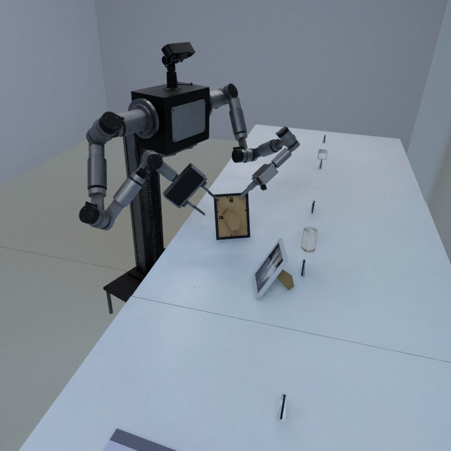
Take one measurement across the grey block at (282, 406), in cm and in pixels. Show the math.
Real span ≈ 6.7 cm
Opposite edges: (280, 419), (284, 394)
Span in pixels = sqrt((284 - 280)^2 + (419 - 394)^2) = 25 px
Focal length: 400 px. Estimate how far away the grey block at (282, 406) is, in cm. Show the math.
Distance = focal length * real span / span in pixels = 400 * 6.7 / 25 = 107.2 cm
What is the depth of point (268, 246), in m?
1.794
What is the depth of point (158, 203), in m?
2.074
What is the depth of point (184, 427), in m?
1.031
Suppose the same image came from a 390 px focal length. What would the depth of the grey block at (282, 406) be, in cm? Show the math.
Distance = focal length * real span / span in pixels = 390 * 6.7 / 25 = 104.5 cm
